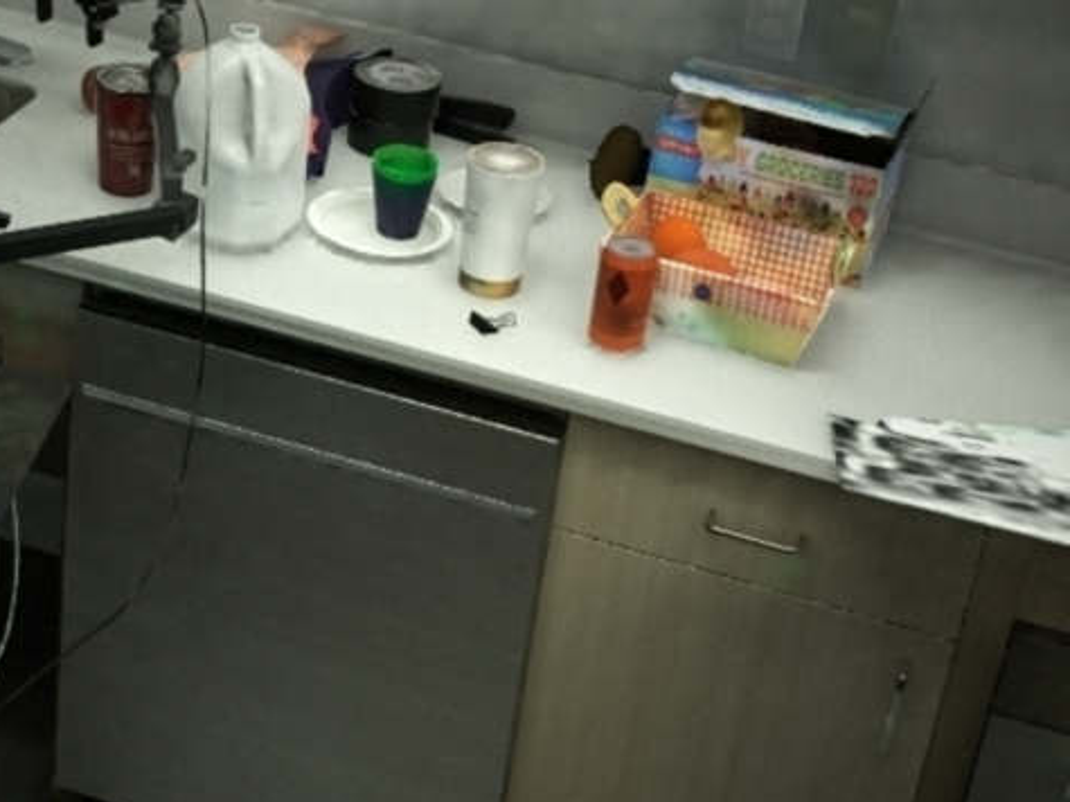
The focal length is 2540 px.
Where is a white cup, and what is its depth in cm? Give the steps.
Pixel: (494, 262)
Edge pixels: (461, 228), (531, 234)
Apparent size = sqrt((531 - 461)**2 + (234 - 228)**2) = 70 px
Real size ~ 8.0 cm
Distance from the camera = focal length * real size / apparent size = 2540 * 8.0 / 70 = 290.3 cm
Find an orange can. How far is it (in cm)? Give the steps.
Pixel: (620, 287)
Edge pixels: (612, 351), (633, 236)
Apparent size = sqrt((633 - 612)**2 + (351 - 236)**2) = 117 px
Real size ~ 13.0 cm
Distance from the camera = focal length * real size / apparent size = 2540 * 13.0 / 117 = 282.2 cm
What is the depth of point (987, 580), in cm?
271.6
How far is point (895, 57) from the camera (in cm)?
312.8
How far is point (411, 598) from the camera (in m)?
2.971
